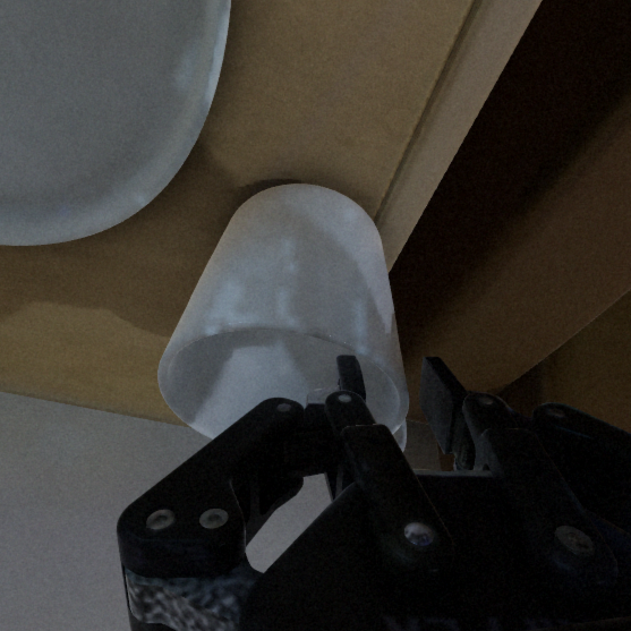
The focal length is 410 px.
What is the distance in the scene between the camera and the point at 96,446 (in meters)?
0.53

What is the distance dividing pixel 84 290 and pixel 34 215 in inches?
2.54

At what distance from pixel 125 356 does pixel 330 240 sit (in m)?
0.23

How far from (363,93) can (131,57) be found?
0.09 metres

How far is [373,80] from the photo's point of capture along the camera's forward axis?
160mm

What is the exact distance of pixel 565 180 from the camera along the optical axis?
0.753 feet

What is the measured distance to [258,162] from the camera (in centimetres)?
18.8

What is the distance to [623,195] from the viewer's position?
0.23 metres

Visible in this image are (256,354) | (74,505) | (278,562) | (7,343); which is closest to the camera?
(278,562)

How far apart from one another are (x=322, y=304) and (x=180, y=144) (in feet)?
0.30

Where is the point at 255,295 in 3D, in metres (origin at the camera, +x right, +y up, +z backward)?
(-0.018, 0.006, -0.126)

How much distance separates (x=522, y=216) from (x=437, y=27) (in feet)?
0.46

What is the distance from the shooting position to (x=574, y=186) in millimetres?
230

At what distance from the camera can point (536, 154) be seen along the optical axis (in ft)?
0.81

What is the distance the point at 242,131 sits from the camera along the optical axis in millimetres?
178

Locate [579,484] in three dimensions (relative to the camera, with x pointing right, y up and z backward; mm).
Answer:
(75, -48, -118)

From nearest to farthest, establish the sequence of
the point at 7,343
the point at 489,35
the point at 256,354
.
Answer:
the point at 489,35 < the point at 256,354 < the point at 7,343

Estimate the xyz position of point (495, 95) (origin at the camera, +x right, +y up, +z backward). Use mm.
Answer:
(138, 168, -320)

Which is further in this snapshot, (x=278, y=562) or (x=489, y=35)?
(x=489, y=35)

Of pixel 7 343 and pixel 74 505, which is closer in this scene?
pixel 7 343

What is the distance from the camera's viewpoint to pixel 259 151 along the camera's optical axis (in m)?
0.18

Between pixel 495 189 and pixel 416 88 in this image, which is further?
pixel 495 189

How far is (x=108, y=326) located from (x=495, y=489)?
27.1 cm
